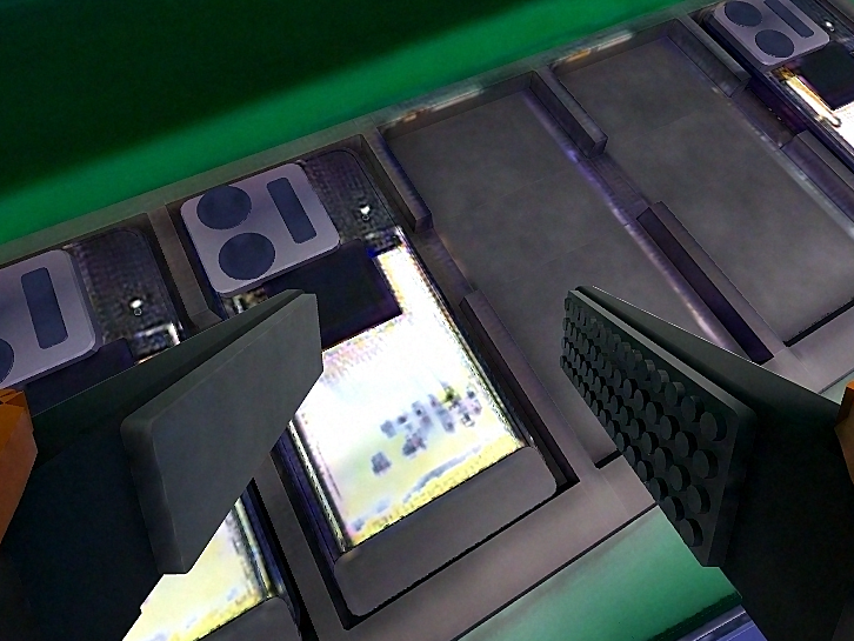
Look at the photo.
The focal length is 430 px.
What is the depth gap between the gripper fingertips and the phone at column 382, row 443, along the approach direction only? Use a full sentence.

In the pointing direction, the distance still to close between the jaws and the phone at column 382, row 443 is 2 centimeters.

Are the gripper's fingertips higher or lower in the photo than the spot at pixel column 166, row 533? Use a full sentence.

In the photo, the gripper's fingertips appear higher than the spot at pixel column 166, row 533.

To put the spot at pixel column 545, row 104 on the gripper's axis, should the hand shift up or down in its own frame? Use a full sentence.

In the end effector's frame, the vertical direction toward the spot at pixel column 545, row 104 is up.

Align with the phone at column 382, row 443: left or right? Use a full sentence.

To line up with the phone at column 382, row 443, the gripper must shift left.

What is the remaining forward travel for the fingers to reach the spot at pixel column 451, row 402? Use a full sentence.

Along the tool axis, the spot at pixel column 451, row 402 sits beyond the tool tip by 3 centimeters.

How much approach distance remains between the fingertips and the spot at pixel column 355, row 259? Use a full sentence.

Along the gripper's pointing direction, the spot at pixel column 355, row 259 lies ahead of the fingertips by 6 centimeters.

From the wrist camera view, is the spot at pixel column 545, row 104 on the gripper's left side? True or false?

False.

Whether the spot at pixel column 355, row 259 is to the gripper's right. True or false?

False.

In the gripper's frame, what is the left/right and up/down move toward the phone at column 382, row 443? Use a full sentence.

The sideways and vertical offset from the gripper's axis to the phone at column 382, row 443 is 2 centimeters to the left and 5 centimeters down.

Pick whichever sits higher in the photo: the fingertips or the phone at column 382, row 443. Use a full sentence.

The fingertips are higher in the photo.

